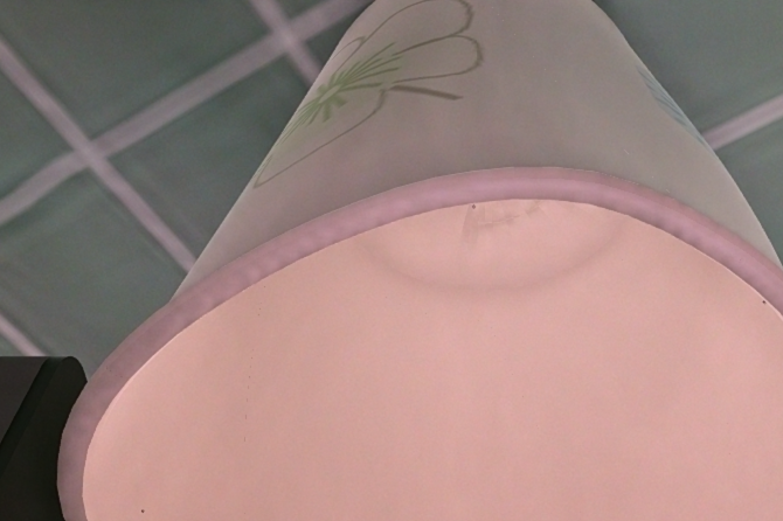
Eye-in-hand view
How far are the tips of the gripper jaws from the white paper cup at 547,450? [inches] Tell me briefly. Estimated at 1.3 inches.
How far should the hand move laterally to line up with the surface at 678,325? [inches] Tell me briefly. For the surface at 678,325: 1.0 inches to the right.
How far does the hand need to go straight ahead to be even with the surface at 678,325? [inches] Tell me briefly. Around 1.1 inches to go.
